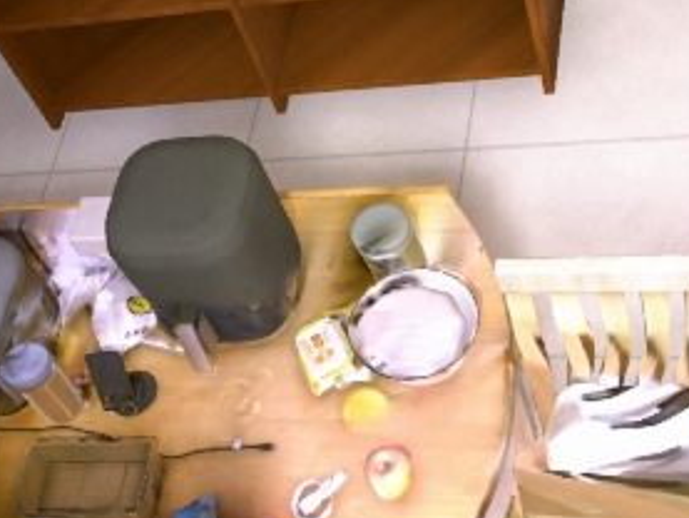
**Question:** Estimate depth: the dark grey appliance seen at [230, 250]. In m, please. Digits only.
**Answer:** 1.97

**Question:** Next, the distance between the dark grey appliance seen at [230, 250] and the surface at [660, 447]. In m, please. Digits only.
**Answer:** 0.71

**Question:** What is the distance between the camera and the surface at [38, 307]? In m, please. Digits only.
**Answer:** 2.22

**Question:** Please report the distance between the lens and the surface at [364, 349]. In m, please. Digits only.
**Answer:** 2.01

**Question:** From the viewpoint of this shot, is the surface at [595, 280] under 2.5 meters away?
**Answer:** Yep.

